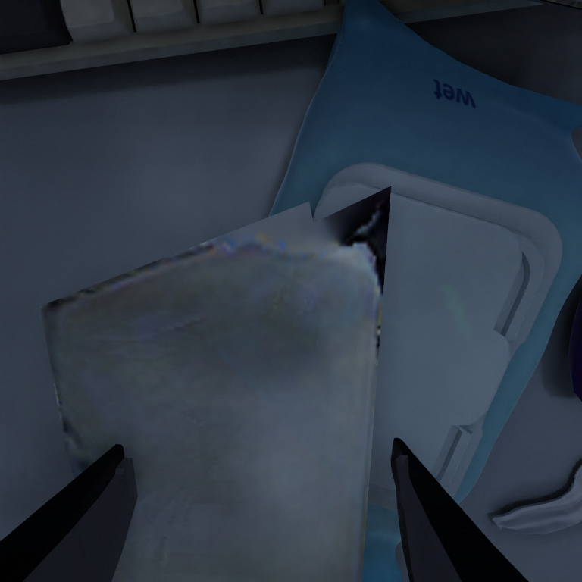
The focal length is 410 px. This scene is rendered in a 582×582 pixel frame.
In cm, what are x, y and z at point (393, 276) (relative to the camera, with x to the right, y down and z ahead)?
(3.3, -0.5, 13.2)

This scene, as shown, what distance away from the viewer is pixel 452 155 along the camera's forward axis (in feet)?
0.437

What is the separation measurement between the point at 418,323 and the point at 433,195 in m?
0.041

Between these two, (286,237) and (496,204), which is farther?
(496,204)

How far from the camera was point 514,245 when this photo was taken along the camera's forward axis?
126 millimetres

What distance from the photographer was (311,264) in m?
0.084

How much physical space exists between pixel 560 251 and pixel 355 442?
3.52 inches

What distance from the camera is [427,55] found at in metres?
0.155

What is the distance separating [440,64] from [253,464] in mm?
154

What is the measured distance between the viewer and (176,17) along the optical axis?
0.146 m

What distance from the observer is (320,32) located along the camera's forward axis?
0.536 ft

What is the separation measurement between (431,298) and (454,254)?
0.051 feet

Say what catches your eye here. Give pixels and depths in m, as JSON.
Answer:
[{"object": "white wet wipe", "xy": [521, 520], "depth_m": 0.209}]

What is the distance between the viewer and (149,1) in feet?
0.468

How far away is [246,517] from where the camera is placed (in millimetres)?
103

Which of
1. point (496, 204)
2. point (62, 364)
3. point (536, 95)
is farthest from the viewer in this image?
point (536, 95)

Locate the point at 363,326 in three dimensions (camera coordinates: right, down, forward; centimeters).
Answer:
(1.6, 0.8, 8.9)

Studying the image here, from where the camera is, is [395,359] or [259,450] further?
[395,359]
